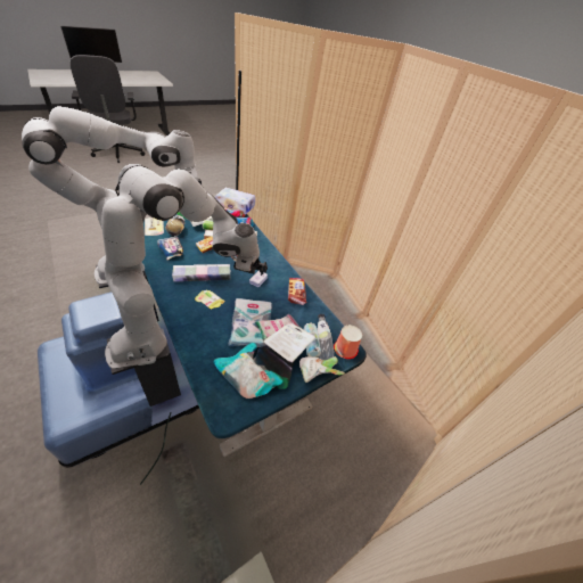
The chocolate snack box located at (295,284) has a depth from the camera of 1.60m.
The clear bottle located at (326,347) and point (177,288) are 0.78m apart.
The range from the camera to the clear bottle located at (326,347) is 1.30m.
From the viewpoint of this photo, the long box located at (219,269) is 1.61m away.
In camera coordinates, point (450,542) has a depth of 0.44m.
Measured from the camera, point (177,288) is 1.54m away.
